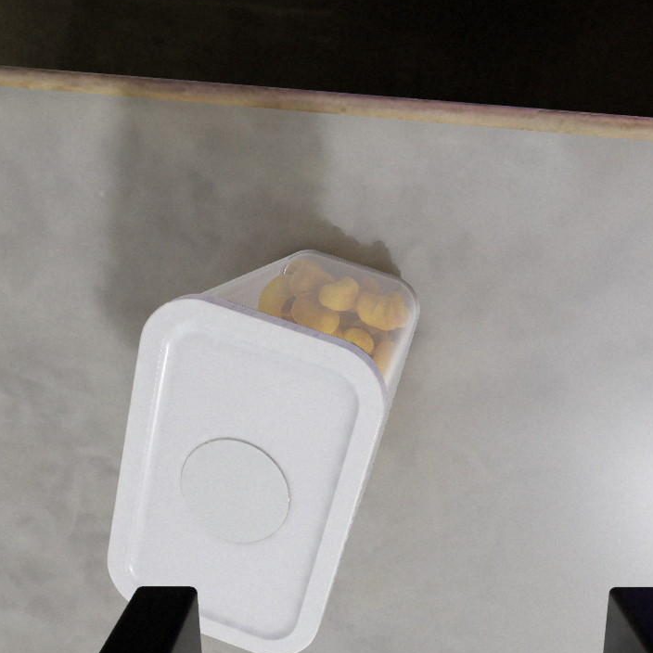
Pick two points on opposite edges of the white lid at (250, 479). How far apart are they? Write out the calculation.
Physical size ≈ 10.6 cm
Edges: (124, 441), (356, 511)
Apparent size = sqrt((356 - 124)^2 + (511 - 441)^2) = 242 px
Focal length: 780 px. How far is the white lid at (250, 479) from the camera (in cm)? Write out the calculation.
Distance = focal length * physical size / apparent size = 780 * 10.6 / 242 = 34.2 cm
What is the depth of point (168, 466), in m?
0.344
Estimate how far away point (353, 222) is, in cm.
44.6
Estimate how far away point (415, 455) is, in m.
0.493
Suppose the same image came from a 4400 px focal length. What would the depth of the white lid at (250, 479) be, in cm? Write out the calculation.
Distance = focal length * physical size / apparent size = 4400 * 10.6 / 242 = 192.7 cm
